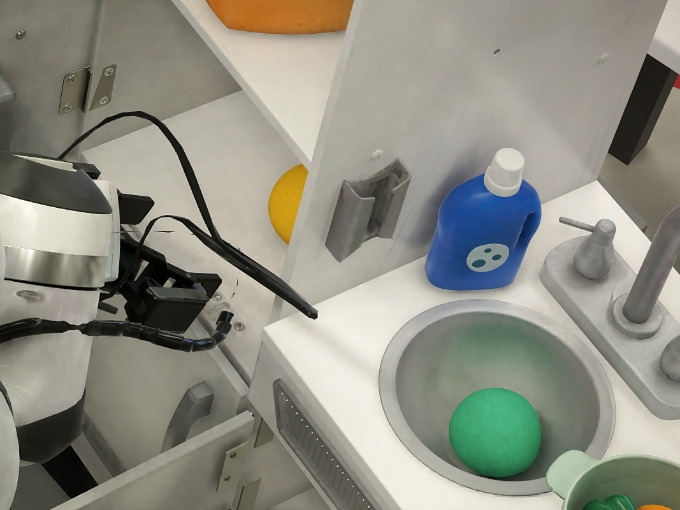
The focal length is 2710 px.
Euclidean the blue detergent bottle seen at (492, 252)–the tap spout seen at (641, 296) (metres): 0.11
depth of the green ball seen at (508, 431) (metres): 1.85
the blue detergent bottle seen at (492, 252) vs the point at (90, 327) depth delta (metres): 0.28
